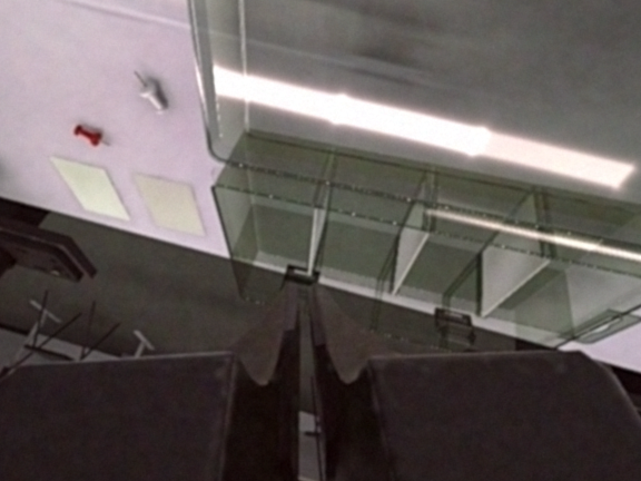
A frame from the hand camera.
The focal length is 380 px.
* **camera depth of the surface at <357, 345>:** 8.3 cm.
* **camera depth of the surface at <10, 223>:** 36.7 cm.
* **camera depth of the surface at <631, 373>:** 128.7 cm.
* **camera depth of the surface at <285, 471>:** 8.1 cm.
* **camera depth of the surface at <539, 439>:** 2.9 cm.
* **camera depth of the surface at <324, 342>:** 8.7 cm.
